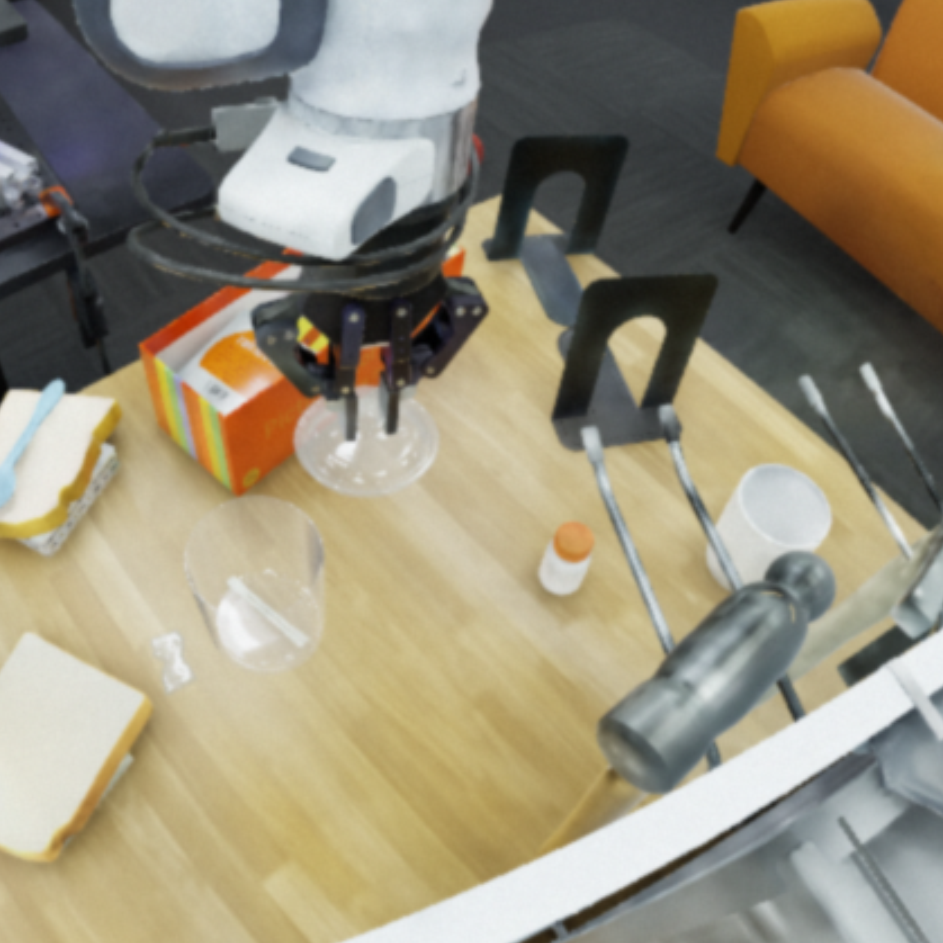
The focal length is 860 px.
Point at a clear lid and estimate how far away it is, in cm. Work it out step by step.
Pixel: (401, 466)
Edge pixels: (295, 441), (438, 441)
Apparent size = 438 − 295 = 143 px
Real size ≈ 9.2 cm
Distance = focal length × real size ÷ apparent size = 860 × 9.2 ÷ 143 = 55.3 cm
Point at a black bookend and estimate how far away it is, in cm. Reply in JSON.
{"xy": [586, 361], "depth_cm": 69.6}
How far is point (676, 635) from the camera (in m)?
0.638
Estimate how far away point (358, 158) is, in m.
0.333
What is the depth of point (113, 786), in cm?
47.6
